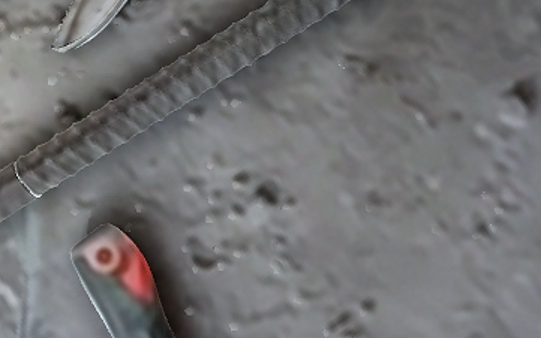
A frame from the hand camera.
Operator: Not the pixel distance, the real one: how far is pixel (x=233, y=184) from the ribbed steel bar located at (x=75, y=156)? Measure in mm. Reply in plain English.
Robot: The distance of pixel (x=233, y=184) from the ribbed steel bar located at (x=75, y=156) is about 68 millimeters.
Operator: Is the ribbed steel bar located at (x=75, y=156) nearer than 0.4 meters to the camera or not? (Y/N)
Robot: Y
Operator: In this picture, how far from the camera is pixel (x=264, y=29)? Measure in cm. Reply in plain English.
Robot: In this image, the depth of pixel (x=264, y=29) is roughly 24.2 centimeters.
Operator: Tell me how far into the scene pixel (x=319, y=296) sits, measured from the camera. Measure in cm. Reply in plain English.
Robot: Pixel (x=319, y=296) appears at a camera distance of 25.7 centimeters.
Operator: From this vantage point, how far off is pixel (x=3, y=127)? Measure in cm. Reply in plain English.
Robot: From the lens, pixel (x=3, y=127) is about 25.9 centimeters away.
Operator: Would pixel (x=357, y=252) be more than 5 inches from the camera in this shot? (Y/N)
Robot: Y
